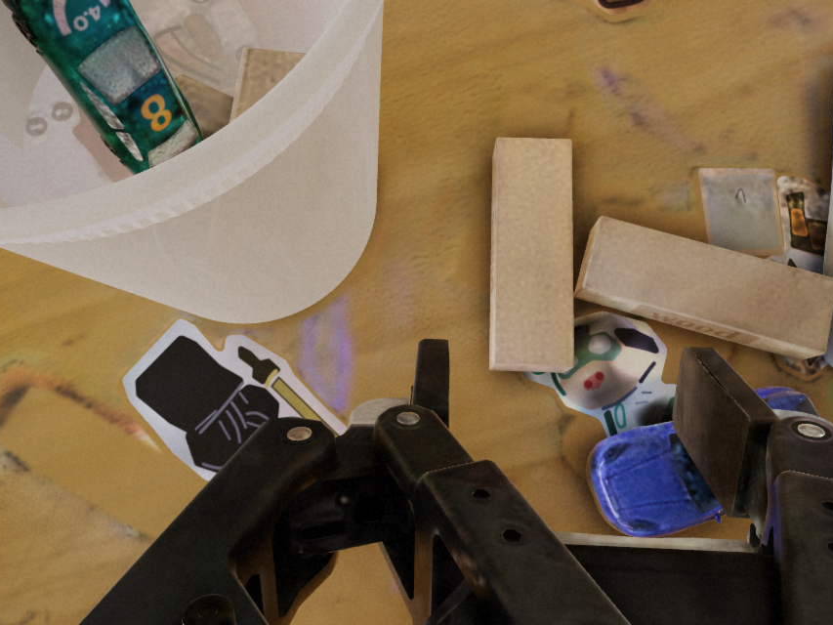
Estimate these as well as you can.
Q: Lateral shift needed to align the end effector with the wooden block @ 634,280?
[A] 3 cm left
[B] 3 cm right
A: [B]
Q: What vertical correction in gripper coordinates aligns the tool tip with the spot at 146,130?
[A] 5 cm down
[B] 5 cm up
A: [B]
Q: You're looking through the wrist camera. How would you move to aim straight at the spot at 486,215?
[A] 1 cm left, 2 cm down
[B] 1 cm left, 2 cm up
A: [B]
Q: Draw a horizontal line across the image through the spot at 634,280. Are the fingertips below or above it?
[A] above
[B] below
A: [B]
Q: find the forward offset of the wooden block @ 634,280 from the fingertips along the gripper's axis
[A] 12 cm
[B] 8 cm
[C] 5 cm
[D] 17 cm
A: [C]
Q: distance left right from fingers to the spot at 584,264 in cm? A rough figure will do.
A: 2 cm right
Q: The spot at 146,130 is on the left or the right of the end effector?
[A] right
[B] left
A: [B]
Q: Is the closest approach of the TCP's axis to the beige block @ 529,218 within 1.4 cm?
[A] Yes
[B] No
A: [B]
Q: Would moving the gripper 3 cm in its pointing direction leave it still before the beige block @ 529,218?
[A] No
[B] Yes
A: [B]
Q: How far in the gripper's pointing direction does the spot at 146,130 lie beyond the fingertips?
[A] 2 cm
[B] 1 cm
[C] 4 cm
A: [C]
